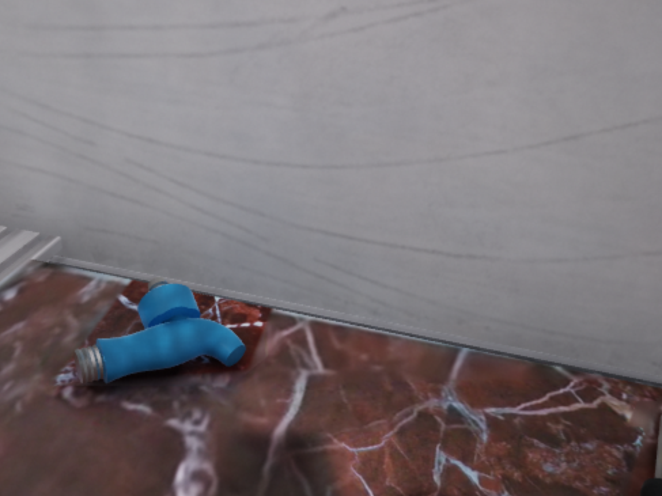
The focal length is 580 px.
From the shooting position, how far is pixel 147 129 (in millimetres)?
440

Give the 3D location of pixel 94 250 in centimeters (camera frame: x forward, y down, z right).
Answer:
(49.5, 0.2, -20.5)

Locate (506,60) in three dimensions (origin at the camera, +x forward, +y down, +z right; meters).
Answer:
(0.389, -0.122, 0.114)

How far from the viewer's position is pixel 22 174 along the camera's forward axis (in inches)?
18.51

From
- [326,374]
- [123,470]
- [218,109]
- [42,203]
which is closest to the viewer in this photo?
[123,470]

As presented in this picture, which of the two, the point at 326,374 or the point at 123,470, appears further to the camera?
the point at 326,374

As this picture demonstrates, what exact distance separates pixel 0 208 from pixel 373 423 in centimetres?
36.7

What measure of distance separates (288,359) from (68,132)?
25.0cm

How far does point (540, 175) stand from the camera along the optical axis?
420mm

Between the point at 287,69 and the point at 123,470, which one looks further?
the point at 287,69

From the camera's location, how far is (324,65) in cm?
40.4

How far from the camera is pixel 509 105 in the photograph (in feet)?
1.315

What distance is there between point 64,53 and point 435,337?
34.7cm

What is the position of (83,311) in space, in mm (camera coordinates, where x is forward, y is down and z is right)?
(396, 45, -172)

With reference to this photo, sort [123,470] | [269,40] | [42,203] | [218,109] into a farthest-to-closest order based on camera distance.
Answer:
[42,203], [218,109], [269,40], [123,470]

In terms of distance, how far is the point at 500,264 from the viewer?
0.454m

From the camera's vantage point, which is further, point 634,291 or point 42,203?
point 42,203

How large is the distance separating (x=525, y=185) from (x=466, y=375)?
143 mm

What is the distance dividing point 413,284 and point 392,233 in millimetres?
49

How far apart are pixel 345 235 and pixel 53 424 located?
0.247 metres

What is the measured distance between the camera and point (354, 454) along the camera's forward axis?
1.039ft

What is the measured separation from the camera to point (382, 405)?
35.5 centimetres

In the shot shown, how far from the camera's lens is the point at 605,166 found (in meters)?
0.411
